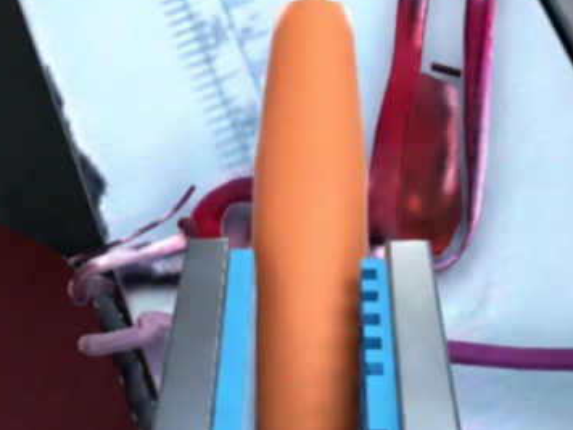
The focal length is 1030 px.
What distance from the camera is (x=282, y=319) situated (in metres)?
0.136

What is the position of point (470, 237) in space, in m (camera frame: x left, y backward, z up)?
(-0.041, -0.230, -0.005)

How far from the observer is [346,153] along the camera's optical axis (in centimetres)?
14.3

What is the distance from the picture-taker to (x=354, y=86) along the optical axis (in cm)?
14.9

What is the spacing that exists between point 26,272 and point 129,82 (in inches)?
17.32

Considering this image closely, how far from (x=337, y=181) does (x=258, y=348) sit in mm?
25

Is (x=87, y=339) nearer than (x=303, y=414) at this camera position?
No

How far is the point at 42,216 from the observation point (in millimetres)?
1014

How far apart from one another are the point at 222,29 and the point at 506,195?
8.2cm

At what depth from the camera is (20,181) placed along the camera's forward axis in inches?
40.39

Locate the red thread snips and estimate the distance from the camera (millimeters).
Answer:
(399, 200), 236 millimeters

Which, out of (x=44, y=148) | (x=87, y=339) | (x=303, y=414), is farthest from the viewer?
(x=44, y=148)

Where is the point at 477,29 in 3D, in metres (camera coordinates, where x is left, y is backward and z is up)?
(-0.046, -0.249, 0.045)

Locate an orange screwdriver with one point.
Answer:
(300,147)

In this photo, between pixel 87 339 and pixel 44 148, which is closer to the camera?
pixel 87 339

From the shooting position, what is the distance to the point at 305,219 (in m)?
0.139

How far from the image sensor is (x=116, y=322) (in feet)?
2.474

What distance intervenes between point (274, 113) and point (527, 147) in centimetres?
11.6

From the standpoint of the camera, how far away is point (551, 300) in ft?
0.770
